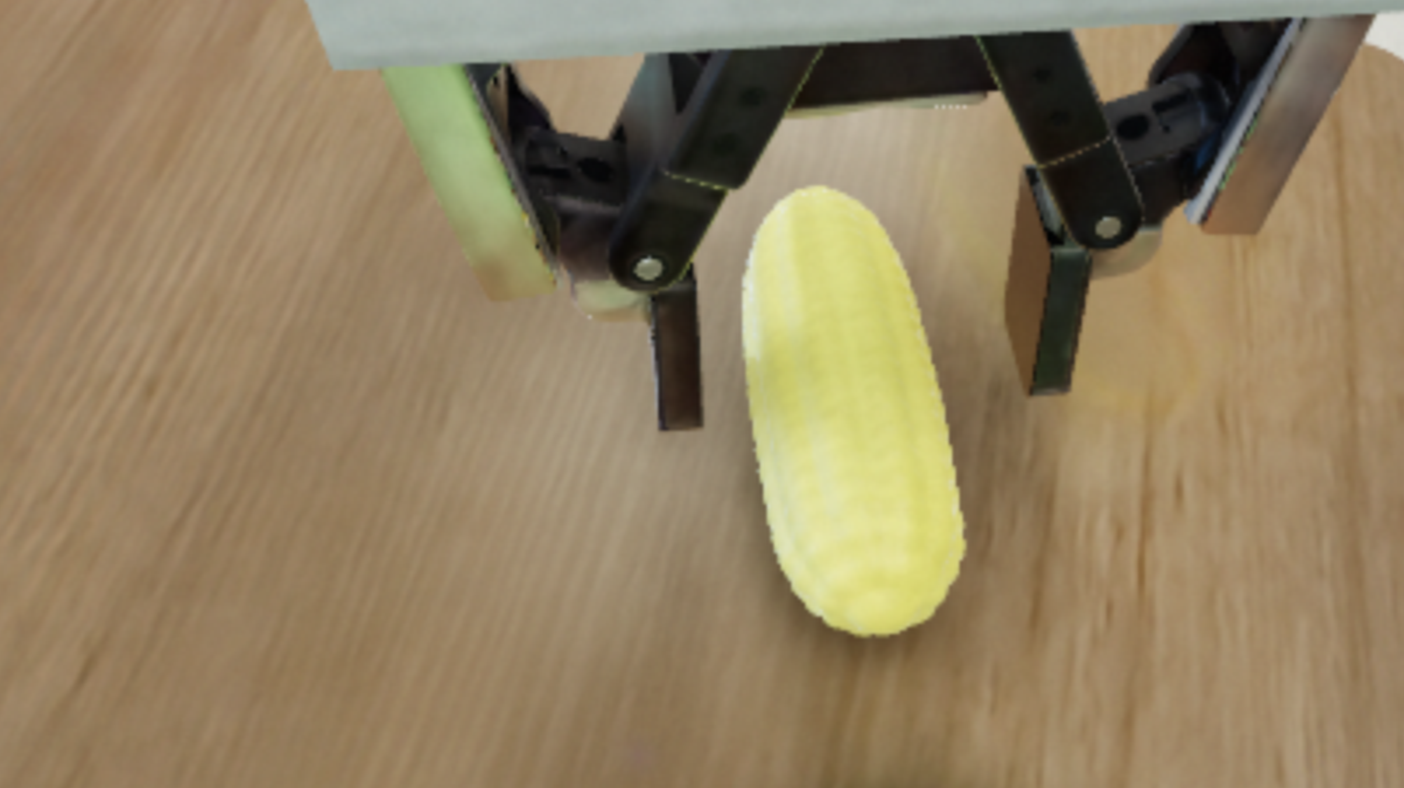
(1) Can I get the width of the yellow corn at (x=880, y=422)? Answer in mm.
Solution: about 33 millimeters
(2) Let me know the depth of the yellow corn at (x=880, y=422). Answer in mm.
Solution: about 288 millimeters
